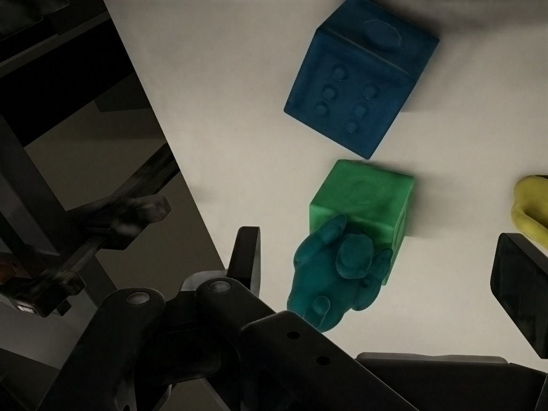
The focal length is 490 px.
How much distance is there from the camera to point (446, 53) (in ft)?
0.878

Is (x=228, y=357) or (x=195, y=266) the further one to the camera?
(x=195, y=266)

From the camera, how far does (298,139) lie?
1.152ft

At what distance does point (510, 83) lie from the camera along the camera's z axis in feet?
0.861

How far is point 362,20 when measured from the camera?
10.07 inches

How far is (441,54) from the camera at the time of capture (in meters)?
0.269

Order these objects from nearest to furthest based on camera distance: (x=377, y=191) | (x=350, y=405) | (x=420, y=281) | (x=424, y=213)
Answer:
1. (x=350, y=405)
2. (x=377, y=191)
3. (x=424, y=213)
4. (x=420, y=281)

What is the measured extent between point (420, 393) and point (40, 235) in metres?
0.371

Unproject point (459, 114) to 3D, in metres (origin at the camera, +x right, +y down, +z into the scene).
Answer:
(0.108, -0.053, 0.286)

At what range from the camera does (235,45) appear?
1.071 ft

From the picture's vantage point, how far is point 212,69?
0.347m

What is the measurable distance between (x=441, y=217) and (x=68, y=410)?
0.975 ft

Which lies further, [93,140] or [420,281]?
[93,140]

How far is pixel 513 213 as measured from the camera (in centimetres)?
26.8

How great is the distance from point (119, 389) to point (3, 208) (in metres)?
0.359

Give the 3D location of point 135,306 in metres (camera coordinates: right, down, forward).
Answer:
(-0.031, 0.022, 0.109)

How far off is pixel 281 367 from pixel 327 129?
0.196 m
